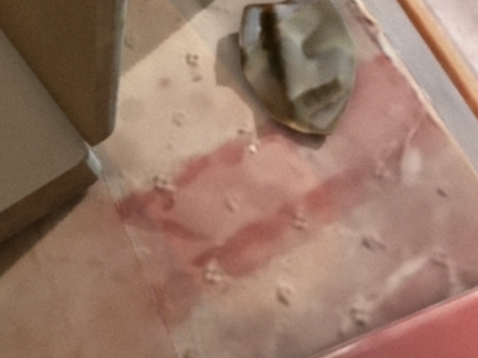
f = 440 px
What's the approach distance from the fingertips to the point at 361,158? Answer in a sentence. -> Along where the gripper points, the separation between its tips and the point at 361,158 is 19.8 centimetres.
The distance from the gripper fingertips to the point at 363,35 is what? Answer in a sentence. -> Distance from the claw tips to the point at 363,35 is estimated at 31.7 centimetres.
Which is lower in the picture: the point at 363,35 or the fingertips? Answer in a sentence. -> The fingertips are lower in the picture.
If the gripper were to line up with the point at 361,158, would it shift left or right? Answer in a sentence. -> Measured against the claw, the point at 361,158 lies right.
